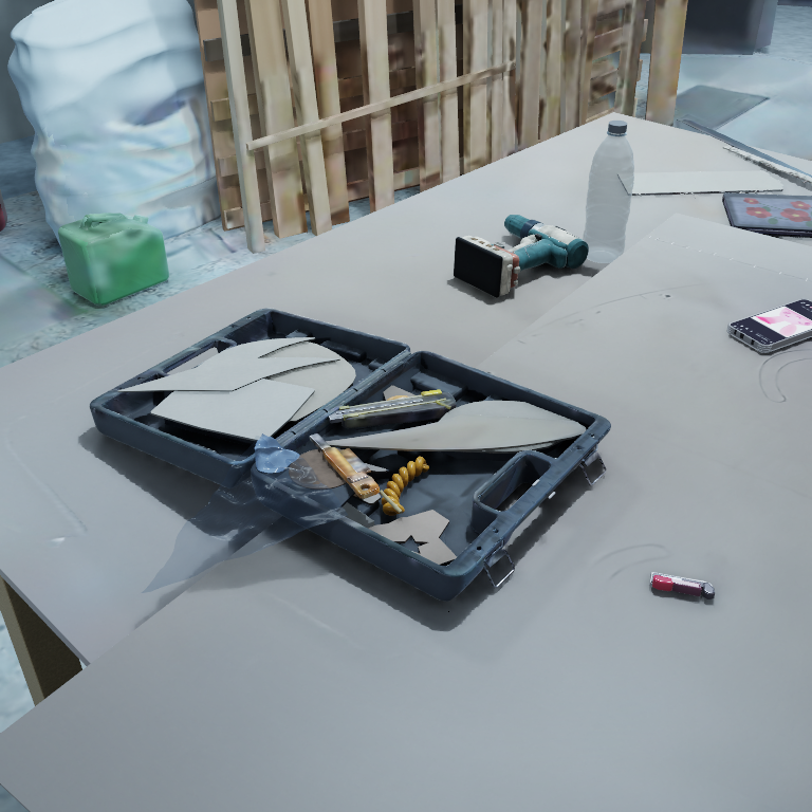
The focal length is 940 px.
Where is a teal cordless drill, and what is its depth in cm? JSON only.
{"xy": [480, 266], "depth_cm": 150.3}
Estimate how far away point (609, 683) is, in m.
0.840
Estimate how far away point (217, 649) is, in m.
0.875
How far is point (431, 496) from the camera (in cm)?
104.1
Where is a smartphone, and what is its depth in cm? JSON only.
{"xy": [795, 315], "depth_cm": 136.5}
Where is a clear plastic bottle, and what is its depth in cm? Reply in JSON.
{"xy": [615, 161], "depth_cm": 150.0}
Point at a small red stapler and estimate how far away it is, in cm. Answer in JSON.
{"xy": [674, 585], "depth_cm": 92.5}
